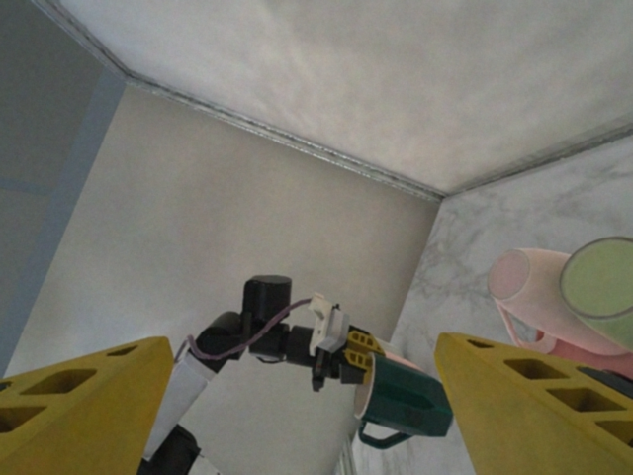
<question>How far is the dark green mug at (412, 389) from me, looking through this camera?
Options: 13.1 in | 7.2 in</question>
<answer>13.1 in</answer>
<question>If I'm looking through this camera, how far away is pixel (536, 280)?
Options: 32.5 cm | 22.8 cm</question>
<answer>22.8 cm</answer>
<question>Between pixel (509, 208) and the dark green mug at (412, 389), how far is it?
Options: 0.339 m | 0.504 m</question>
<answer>0.339 m</answer>
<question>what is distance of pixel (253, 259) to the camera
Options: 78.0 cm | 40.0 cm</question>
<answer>78.0 cm</answer>
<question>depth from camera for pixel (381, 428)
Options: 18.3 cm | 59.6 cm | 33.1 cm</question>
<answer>59.6 cm</answer>
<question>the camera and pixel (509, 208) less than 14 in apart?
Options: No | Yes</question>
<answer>No</answer>
